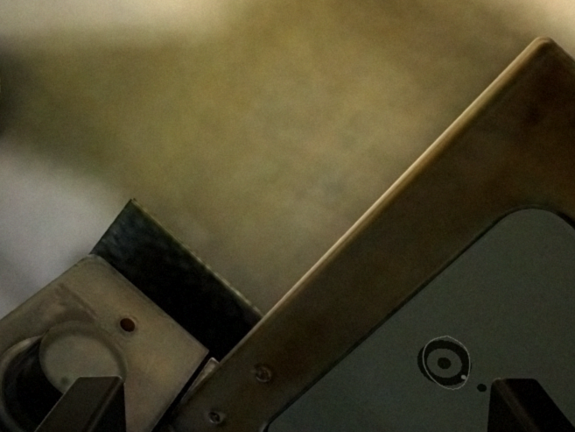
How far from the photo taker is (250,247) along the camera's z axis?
0.917 feet

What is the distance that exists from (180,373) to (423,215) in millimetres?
133

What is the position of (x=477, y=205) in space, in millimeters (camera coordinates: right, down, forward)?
(53, -3, 173)

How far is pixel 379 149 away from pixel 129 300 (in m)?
0.124

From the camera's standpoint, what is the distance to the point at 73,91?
0.906 ft

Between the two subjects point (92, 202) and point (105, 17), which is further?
point (92, 202)

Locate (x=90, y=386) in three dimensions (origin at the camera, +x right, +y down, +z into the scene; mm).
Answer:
(-30, 26, 96)

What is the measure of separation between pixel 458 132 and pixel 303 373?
0.322 ft

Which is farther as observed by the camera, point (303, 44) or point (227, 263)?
point (227, 263)

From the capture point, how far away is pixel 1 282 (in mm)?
336

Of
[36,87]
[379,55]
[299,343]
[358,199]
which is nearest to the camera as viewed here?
[299,343]

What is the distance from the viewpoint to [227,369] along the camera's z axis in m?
0.223

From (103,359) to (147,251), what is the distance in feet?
0.295

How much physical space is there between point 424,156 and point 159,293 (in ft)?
0.561

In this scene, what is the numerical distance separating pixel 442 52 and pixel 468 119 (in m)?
0.067

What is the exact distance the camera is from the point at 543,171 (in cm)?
16.4

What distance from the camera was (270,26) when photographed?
0.238 m

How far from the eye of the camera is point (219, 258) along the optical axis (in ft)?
0.942

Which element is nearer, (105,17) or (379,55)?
(379,55)

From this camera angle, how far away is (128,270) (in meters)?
0.304

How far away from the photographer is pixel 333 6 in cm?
22.8

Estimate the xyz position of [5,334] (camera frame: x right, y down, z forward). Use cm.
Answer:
(-10.0, 4.2, 22.2)

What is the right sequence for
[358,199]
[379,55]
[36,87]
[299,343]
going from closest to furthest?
1. [299,343]
2. [379,55]
3. [358,199]
4. [36,87]
